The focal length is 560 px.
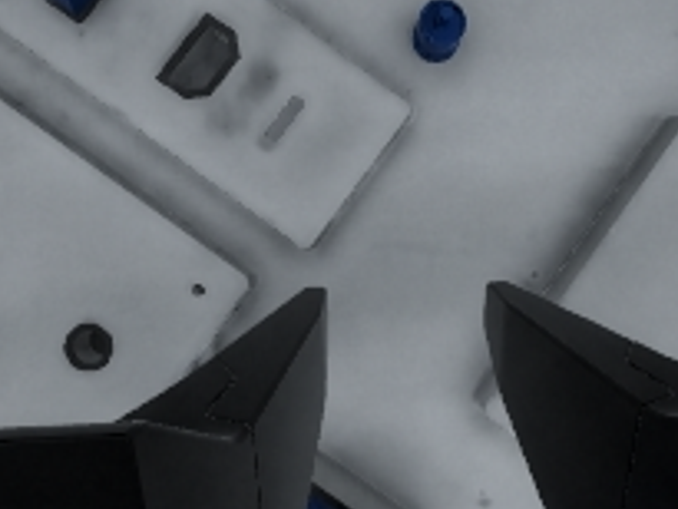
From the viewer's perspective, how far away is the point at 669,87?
15.7cm

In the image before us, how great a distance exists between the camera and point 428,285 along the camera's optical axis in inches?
6.45

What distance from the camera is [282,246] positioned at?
0.165 m

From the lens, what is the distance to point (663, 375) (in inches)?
2.49

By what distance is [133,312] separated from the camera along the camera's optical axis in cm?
15.9

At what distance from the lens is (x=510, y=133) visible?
160mm

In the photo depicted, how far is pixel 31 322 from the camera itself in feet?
0.526

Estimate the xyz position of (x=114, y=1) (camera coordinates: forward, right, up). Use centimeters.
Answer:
(15.5, -5.9, 7.0)

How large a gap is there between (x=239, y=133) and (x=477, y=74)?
7.2cm

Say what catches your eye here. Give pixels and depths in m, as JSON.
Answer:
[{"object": "blue grooved cylinder", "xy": [431, 44], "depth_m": 0.147}]

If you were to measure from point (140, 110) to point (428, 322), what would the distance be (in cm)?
10.0

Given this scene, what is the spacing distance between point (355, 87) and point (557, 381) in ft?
0.341

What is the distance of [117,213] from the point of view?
0.517 feet

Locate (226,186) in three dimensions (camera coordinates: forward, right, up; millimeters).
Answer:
(156, -29, 20)

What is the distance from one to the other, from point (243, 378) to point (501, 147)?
11.9cm
